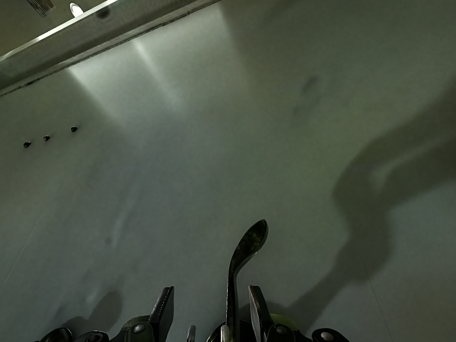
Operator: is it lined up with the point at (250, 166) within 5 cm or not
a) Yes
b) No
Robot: b)
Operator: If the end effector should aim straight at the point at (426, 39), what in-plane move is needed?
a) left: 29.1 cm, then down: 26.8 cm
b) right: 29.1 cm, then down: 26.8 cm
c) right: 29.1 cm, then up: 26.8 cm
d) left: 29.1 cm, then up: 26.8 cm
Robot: c)
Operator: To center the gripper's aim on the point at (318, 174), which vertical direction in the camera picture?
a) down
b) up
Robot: b)
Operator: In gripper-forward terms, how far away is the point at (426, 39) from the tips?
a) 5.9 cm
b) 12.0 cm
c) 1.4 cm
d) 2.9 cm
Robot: b)
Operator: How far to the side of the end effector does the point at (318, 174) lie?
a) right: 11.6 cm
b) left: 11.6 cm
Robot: a)
